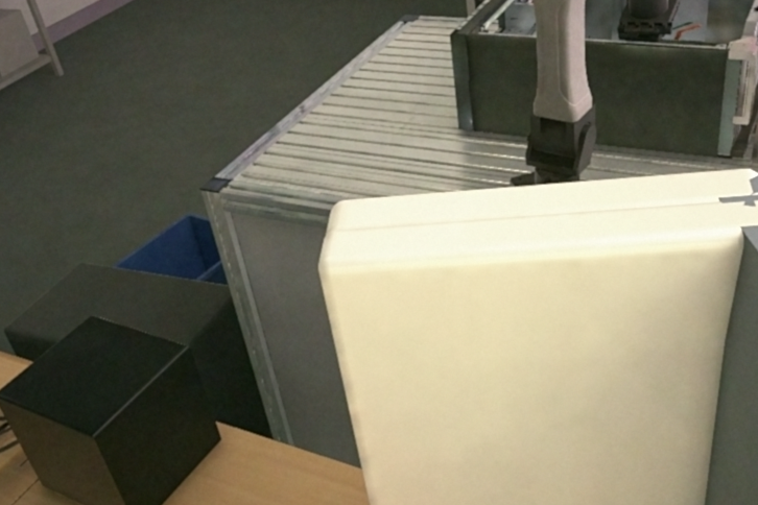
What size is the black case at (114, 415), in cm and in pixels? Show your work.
Real span ≈ 22.0 cm
Endpoints: (55, 343), (176, 490)
Span in pixels = sqrt((176 - 55)^2 + (490 - 343)^2) = 190 px
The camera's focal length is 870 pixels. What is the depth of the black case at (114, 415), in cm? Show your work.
Distance = focal length * real span / span in pixels = 870 * 22.0 / 190 = 100.7 cm
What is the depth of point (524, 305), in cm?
62.4
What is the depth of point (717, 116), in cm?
129.9
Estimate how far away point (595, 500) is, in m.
0.744
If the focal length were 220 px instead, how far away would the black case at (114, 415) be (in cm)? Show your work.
Distance = focal length * real span / span in pixels = 220 * 22.0 / 190 = 25.5 cm
